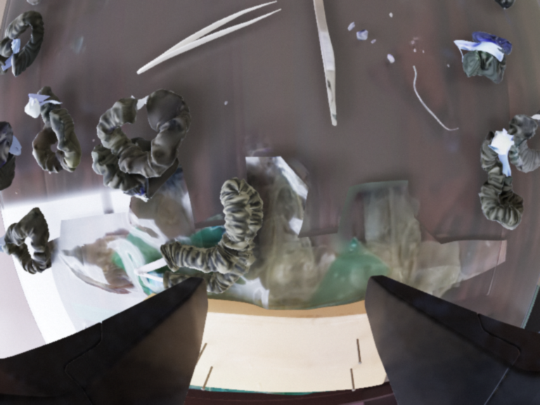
The estimated depth of the olive scrunchie at (236, 247) from the camera is 0.16 meters.
The vector from the surface at (62, 384) to the surface at (243, 228) has a length of 0.13 meters.
Ranking the surface at (62, 384) and the surface at (243, 228) by depth, the farther comes out as the surface at (243, 228).
Looking through the camera, the surface at (65, 130) is about 0.14 meters away.
